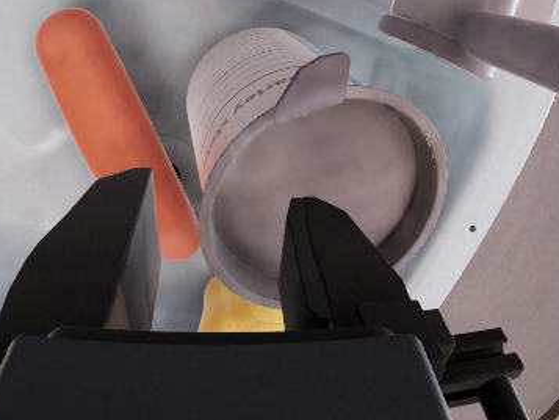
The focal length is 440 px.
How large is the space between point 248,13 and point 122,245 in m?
0.119

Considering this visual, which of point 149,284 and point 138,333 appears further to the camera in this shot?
point 149,284

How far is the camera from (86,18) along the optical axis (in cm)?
12.3

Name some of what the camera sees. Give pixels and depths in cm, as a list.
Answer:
- grey faucet handle (483,46): 5.9 cm

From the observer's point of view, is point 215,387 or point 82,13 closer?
point 215,387

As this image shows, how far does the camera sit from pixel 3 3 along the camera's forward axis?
127 mm

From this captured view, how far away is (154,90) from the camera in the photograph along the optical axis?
0.531 feet

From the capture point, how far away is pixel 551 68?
4.5cm

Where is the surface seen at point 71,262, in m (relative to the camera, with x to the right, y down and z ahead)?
(-0.032, 0.009, 0.063)

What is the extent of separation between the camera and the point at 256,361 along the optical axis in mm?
25

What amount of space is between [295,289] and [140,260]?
29 mm

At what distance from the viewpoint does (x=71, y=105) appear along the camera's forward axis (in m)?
0.130

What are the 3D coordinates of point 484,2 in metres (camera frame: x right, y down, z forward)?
(0.036, -0.034, 0.063)

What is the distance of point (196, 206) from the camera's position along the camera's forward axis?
0.639 ft

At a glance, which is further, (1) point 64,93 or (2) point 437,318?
(1) point 64,93

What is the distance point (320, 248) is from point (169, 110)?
0.364 feet

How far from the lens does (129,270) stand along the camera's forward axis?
2.64 inches

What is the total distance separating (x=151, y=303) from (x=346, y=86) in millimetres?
61
